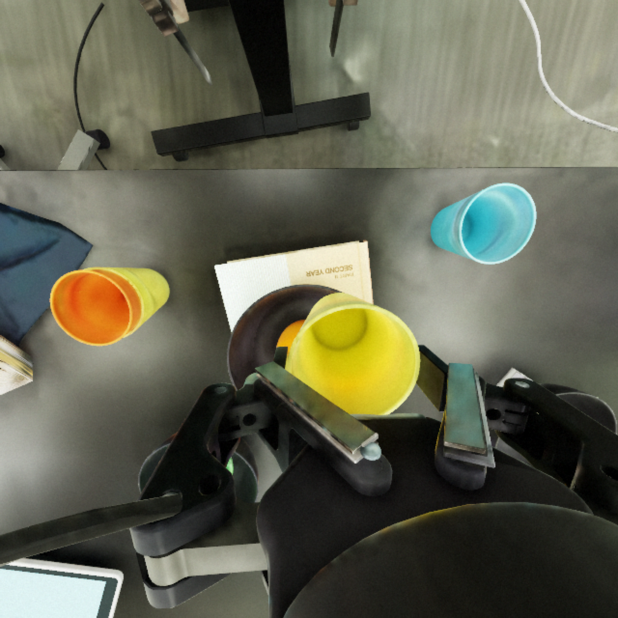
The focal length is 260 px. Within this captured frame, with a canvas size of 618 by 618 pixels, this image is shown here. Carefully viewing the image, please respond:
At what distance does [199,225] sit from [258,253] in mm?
82

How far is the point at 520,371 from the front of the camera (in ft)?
1.33

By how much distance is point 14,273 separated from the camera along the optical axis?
1.073 ft

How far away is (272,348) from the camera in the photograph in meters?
0.34

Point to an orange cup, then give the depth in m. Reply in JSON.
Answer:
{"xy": [87, 310], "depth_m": 0.285}

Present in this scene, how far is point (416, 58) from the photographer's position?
0.89 metres

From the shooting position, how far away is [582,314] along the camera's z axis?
1.258ft

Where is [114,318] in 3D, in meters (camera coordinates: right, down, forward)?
(-0.234, 0.011, 0.308)

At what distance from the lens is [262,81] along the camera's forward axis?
653 millimetres

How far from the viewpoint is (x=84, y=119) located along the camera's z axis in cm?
90.5

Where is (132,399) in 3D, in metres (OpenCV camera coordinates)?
(-0.273, 0.140, 0.397)

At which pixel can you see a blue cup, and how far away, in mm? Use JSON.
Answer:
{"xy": [463, 227], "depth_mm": 339}

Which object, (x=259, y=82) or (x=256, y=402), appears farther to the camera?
(x=259, y=82)

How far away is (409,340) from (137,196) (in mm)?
357

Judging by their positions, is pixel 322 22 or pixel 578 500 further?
pixel 322 22

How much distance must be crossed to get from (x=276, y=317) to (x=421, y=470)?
26.3 cm

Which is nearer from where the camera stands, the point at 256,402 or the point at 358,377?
the point at 256,402

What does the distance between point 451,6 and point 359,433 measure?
1.38 meters

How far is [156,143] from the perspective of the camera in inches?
33.59
